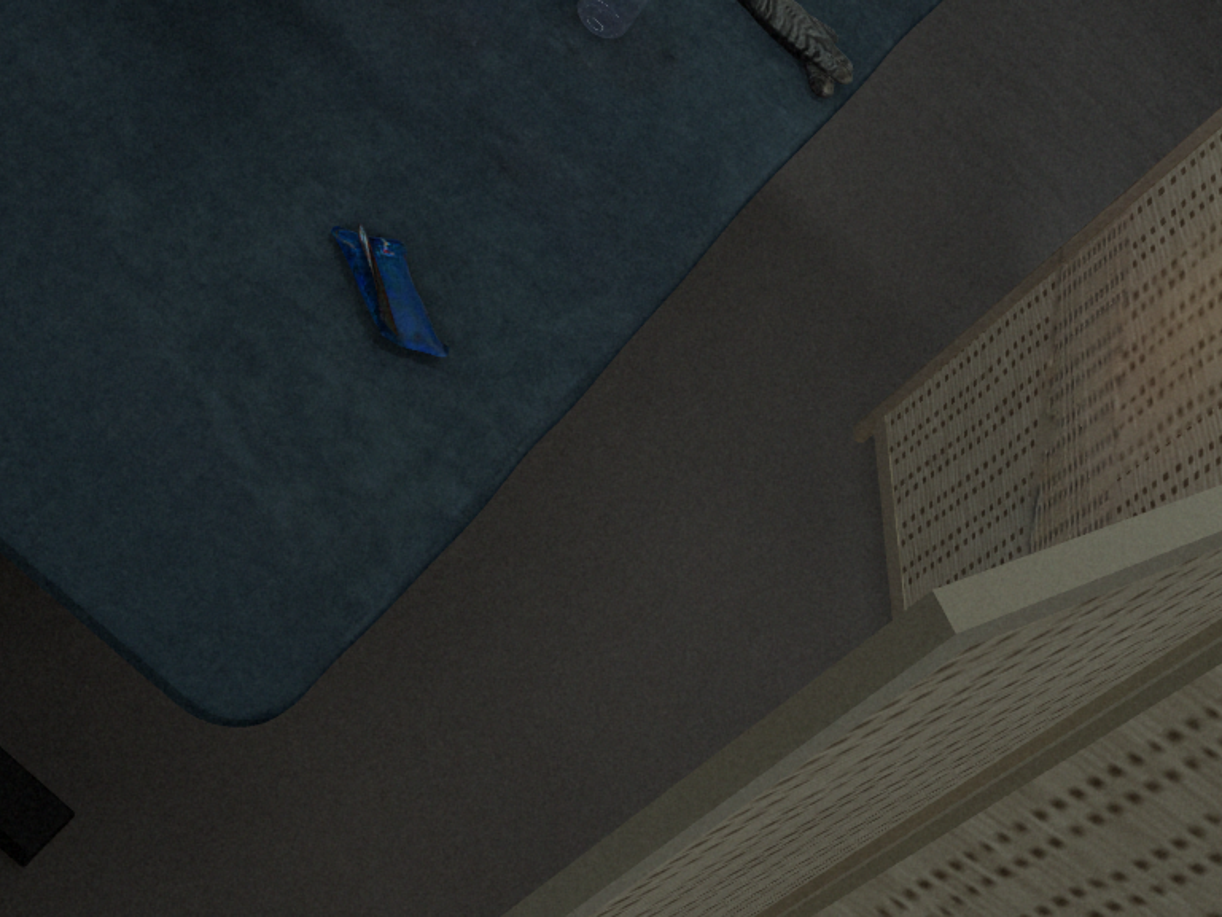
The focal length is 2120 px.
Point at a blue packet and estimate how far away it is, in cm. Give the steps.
Location: (401, 308)
Endpoints: (362, 224), (422, 351)
Size in pixels = √((422 - 362)² + (351 - 224)²) = 140 px
Physical size ≈ 12.5 cm
Distance from the camera = focal length × physical size / size in pixels = 2120 × 12.5 / 140 = 189.3 cm
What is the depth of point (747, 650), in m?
2.803
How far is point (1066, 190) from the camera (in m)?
3.661
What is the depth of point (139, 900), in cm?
221.0
